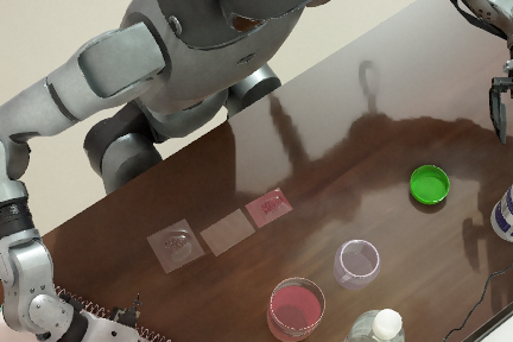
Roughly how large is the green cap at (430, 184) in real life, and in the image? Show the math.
True size ~ 5.7 cm
Edge pixels: (409, 184), (448, 184)
Apparent size = 448 - 409 = 39 px
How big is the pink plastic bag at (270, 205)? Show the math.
True size ~ 5.5 cm
Edge pixels: (251, 216), (285, 198)
Apparent size = sqrt((285 - 251)**2 + (216 - 198)**2) = 38 px
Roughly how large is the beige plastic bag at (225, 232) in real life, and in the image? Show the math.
True size ~ 6.7 cm
Edge pixels: (208, 244), (247, 219)
Apparent size = sqrt((247 - 208)**2 + (244 - 219)**2) = 46 px
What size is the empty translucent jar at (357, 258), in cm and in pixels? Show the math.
True size ~ 6.8 cm
Edge pixels: (357, 239), (357, 289)
Apparent size = 289 - 239 = 50 px
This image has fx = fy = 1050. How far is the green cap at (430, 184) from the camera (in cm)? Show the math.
Depth = focal length * true size / apparent size = 1050 * 5.7 / 39 = 153.5 cm
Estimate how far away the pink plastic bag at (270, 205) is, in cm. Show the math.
Depth = focal length * true size / apparent size = 1050 * 5.5 / 38 = 152.0 cm
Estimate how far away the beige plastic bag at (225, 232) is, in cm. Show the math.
Depth = focal length * true size / apparent size = 1050 * 6.7 / 46 = 152.9 cm
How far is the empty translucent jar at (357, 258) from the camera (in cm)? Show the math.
Depth = focal length * true size / apparent size = 1050 * 6.8 / 50 = 142.8 cm
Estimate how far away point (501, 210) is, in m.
1.47
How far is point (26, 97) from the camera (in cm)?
121.4
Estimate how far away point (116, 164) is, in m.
1.56
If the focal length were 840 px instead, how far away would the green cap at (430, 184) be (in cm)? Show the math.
Depth = focal length * true size / apparent size = 840 * 5.7 / 39 = 122.8 cm
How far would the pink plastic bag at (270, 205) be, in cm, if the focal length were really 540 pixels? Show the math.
Depth = focal length * true size / apparent size = 540 * 5.5 / 38 = 78.2 cm
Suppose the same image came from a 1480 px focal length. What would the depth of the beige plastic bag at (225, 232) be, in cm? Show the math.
Depth = focal length * true size / apparent size = 1480 * 6.7 / 46 = 215.6 cm
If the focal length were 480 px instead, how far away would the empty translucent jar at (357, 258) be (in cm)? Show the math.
Depth = focal length * true size / apparent size = 480 * 6.8 / 50 = 65.3 cm
